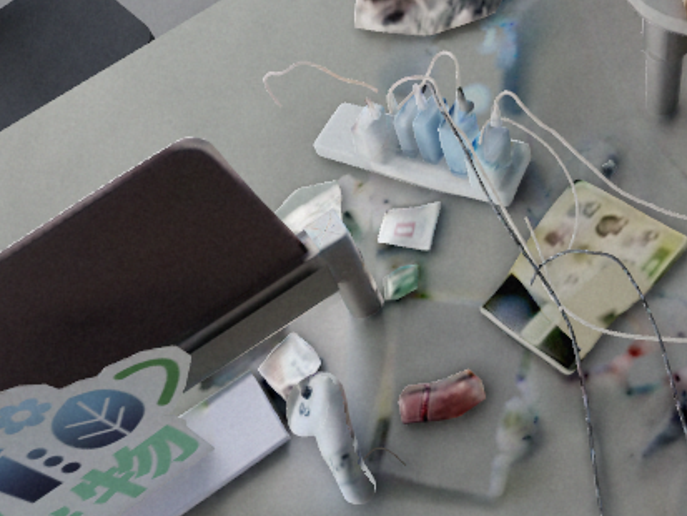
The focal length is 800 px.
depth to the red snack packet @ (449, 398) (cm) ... 76.2
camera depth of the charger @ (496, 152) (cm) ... 81.6
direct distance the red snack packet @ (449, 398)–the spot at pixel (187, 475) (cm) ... 26.9
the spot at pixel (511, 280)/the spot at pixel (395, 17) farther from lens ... spot at pixel (395, 17)
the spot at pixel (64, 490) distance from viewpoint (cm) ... 71.1
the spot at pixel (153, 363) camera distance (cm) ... 66.0
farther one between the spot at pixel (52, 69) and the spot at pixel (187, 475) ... spot at pixel (52, 69)
